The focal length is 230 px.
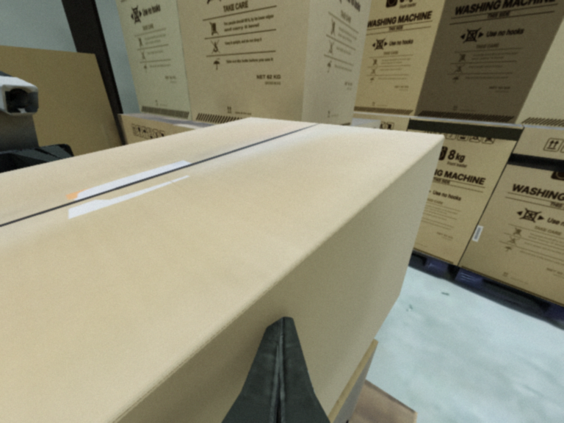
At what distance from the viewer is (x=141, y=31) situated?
1.304 metres

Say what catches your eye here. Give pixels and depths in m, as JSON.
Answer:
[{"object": "appliance carton", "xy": [167, 87], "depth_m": 1.329}]

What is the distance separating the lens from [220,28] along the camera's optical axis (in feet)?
3.198

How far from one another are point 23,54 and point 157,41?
0.662 metres

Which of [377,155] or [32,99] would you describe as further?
[32,99]

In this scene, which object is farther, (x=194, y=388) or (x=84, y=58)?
(x=84, y=58)

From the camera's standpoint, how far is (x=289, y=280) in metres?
0.087

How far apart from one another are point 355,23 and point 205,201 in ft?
4.327

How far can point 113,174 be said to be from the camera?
185 millimetres

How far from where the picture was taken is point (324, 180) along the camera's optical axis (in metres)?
0.147

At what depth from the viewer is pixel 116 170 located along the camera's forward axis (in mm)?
194

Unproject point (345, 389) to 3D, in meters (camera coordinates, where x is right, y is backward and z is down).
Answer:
(0.081, -0.296, 0.228)

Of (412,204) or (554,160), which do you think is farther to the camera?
(554,160)

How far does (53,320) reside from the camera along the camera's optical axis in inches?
2.80

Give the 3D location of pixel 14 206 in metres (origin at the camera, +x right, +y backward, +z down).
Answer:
(-0.168, -0.145, -0.003)

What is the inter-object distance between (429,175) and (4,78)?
42.8 centimetres

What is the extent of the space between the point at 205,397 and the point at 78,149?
75.67 inches

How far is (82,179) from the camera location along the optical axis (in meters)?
0.180
